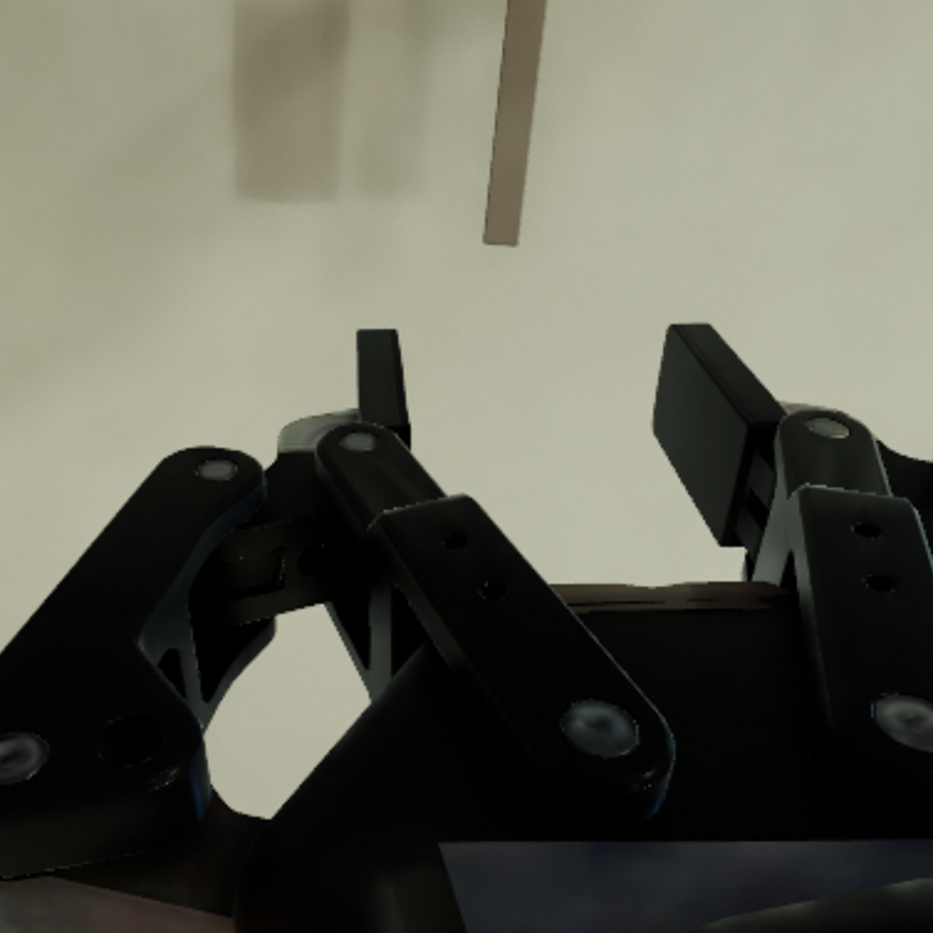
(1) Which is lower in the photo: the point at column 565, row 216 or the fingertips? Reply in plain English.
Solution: In the photo, the fingertips appear lower than the point at column 565, row 216.
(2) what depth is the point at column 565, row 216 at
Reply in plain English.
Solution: In camera coordinates, the point at column 565, row 216 has a depth of 36.6 centimetres.
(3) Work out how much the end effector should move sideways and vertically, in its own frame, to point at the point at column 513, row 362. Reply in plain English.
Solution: The in-plane displacement from the gripper axis to the point at column 513, row 362 amounts to 3.9 centimetres right and 9.5 centimetres down.
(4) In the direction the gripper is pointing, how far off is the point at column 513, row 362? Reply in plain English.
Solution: The fingertips would draw level with the point at column 513, row 362 after a forward move of 20.9 centimetres.
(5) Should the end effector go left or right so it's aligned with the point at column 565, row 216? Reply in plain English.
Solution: Measured against the claw, the point at column 565, row 216 lies right.
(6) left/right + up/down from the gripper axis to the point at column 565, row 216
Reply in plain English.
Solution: To line the gripper up with the point at column 565, row 216 in its own frame, it should move 5.4 centimetres right and 3.3 centimetres down.
